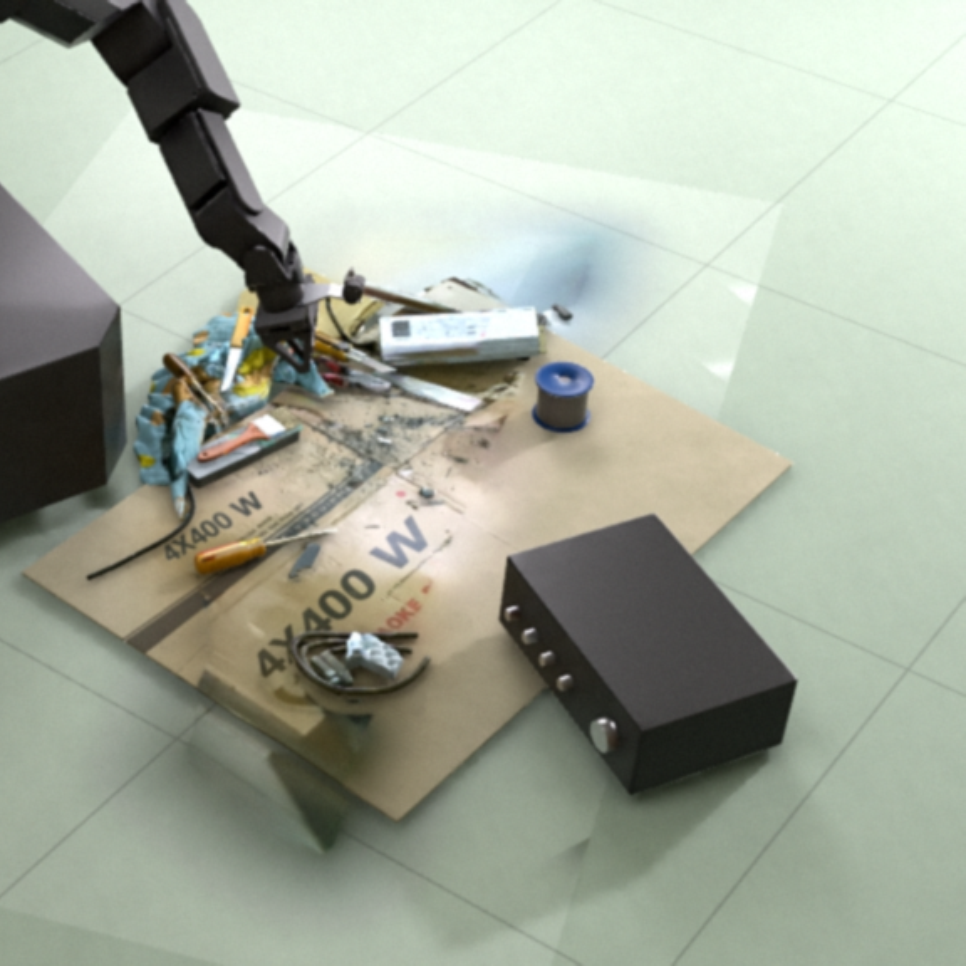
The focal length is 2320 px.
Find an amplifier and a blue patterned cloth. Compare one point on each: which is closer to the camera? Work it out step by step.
Amplifier: at (649, 643), depth ~ 254.7 cm
Blue patterned cloth: at (161, 441), depth ~ 296.4 cm
Compare the depths: 254.7 < 296.4
Closer to the camera: amplifier
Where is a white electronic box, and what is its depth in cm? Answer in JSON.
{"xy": [482, 332], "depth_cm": 310.0}
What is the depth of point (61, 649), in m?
2.693
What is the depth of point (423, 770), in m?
2.539
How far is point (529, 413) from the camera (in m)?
3.044
